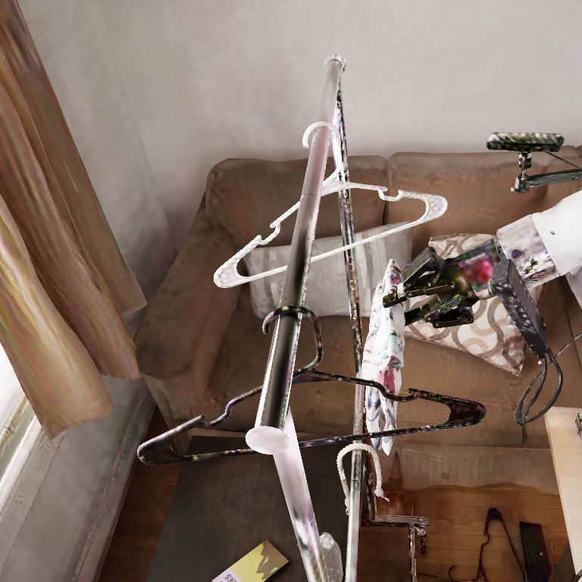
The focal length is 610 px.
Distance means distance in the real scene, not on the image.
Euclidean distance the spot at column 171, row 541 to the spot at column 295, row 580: 0.37 m
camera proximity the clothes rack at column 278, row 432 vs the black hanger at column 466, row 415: the clothes rack
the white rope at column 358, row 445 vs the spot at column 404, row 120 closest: the white rope at column 358, row 445
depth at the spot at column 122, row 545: 2.20 m
